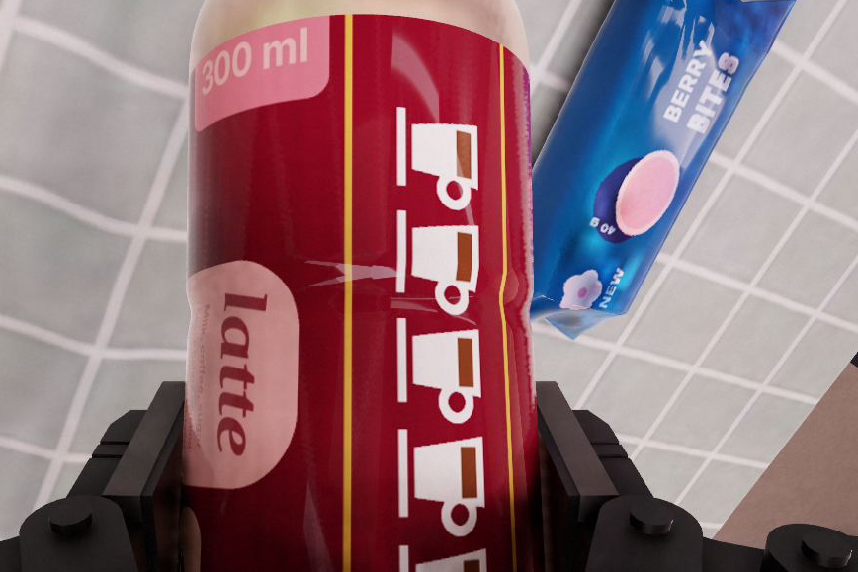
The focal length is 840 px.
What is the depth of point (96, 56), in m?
0.195
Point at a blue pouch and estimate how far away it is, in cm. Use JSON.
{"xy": [666, 53], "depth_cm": 22.1}
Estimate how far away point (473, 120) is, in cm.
11.5
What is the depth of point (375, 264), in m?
0.108
